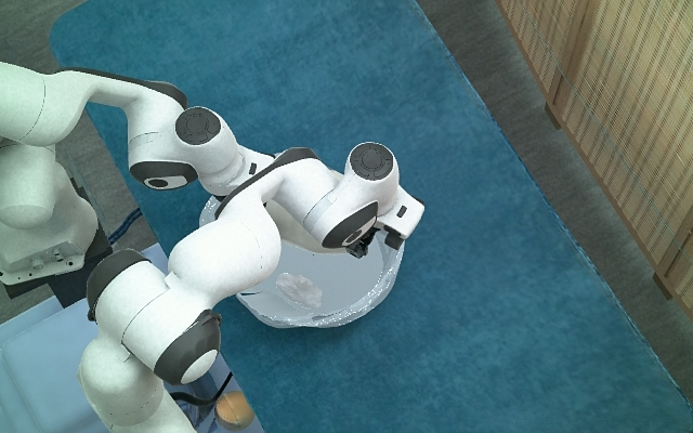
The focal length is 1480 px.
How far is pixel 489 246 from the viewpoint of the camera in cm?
284.6

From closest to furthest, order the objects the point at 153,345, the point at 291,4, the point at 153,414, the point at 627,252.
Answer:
the point at 153,345 → the point at 153,414 → the point at 291,4 → the point at 627,252

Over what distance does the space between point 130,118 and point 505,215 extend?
2.636 feet

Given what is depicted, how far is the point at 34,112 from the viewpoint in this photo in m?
2.222

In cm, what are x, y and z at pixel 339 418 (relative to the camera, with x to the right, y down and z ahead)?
(-1.3, 37.1, 272.7)

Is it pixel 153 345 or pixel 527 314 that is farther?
pixel 527 314

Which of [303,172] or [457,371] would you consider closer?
[303,172]

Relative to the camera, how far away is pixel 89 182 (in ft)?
12.045

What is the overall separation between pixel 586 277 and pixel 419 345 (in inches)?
13.61

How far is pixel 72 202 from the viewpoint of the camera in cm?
270.1

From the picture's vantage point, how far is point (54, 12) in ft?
12.629

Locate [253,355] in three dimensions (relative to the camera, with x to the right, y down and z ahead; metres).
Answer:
(-0.173, 0.260, 2.774)

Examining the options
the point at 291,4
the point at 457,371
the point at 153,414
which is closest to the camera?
the point at 153,414

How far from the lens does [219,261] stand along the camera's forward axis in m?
2.071

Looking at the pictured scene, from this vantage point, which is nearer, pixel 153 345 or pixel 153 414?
pixel 153 345

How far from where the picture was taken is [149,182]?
2.418 metres

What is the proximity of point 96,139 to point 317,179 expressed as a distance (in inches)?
58.83

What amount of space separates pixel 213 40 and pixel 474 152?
0.580 metres

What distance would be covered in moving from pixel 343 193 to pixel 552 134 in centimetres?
148.1

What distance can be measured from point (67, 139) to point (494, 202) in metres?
1.304

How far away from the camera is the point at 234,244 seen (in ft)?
6.884

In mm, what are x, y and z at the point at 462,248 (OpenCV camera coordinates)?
(223, 61, 2845)

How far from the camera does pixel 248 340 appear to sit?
9.137ft
